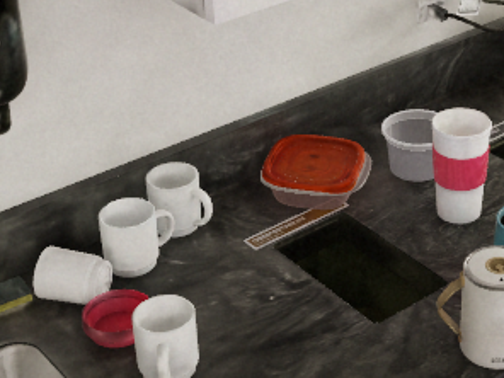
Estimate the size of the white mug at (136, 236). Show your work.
Actual span ≈ 11.2 cm
Edges: (136, 197), (136, 275)
Span in the image = 275 - 197 = 78 px
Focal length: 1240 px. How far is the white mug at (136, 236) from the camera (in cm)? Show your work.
Depth = focal length * actual span / span in the image = 1240 * 11.2 / 78 = 178.1 cm
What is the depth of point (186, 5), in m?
1.495
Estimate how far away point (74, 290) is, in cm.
168.4
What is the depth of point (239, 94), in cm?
197.0
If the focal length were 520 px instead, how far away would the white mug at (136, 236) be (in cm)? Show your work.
Depth = focal length * actual span / span in the image = 520 * 11.2 / 78 = 74.7 cm
